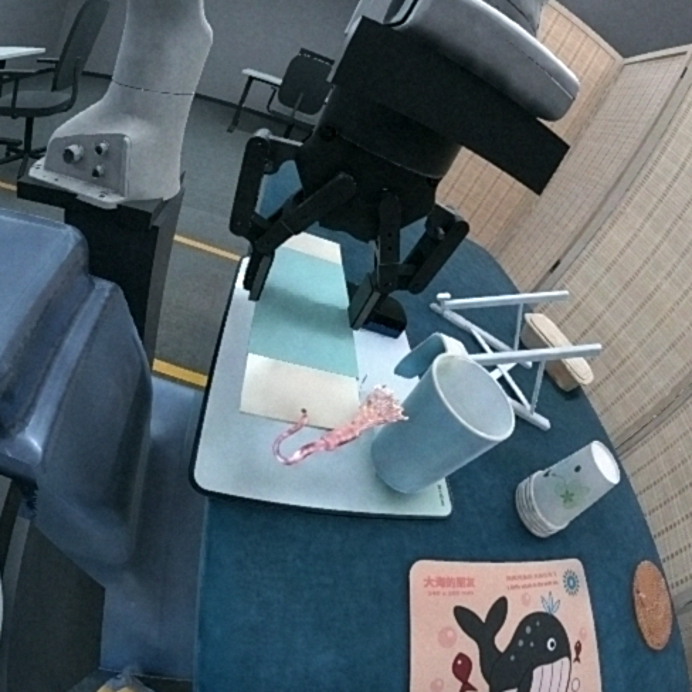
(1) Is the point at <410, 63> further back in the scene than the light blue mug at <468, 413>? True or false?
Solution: False
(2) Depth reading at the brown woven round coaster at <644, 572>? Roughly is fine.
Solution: About 33 centimetres
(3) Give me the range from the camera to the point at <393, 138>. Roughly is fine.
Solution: About 14 centimetres
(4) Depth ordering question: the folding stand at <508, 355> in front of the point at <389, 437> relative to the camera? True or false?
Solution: False
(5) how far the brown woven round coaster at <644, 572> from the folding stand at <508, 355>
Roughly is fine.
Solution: About 42 centimetres
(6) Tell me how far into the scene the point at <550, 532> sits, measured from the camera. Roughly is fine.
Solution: About 31 centimetres
